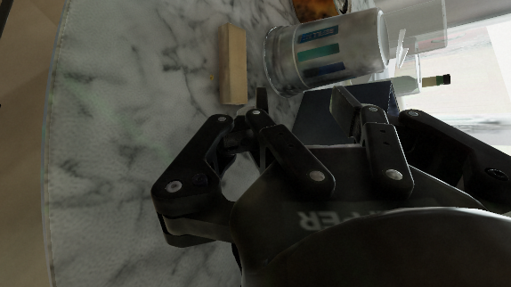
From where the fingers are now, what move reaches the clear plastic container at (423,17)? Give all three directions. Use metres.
Right: 0.113 metres, up: 0.050 metres and forward: 0.051 metres.
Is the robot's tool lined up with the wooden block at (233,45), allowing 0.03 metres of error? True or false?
False.
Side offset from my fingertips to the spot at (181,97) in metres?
Left: 0.093 metres.
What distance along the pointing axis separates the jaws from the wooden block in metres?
0.066 metres.
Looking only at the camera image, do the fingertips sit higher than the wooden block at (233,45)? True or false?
False.
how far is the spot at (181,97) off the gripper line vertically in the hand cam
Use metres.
Down: 0.007 metres.
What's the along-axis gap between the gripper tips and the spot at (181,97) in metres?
0.015 metres.
